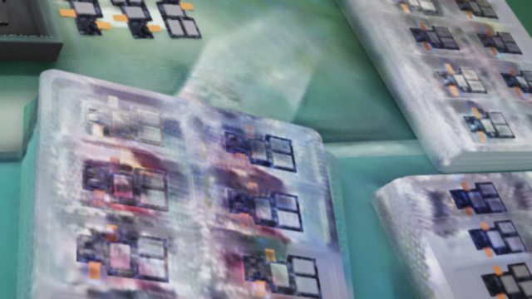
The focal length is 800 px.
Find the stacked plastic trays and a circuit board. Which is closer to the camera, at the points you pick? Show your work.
Stacked plastic trays: at (391, 202), depth: about 105.5 cm
Circuit board: at (142, 266), depth: about 79.9 cm
Compare the depths: 79.9 < 105.5
Closer: circuit board
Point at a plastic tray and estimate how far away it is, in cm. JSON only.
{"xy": [411, 53], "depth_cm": 125.0}
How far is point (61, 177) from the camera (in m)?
0.817
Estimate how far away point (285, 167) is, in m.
0.977
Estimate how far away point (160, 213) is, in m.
0.850
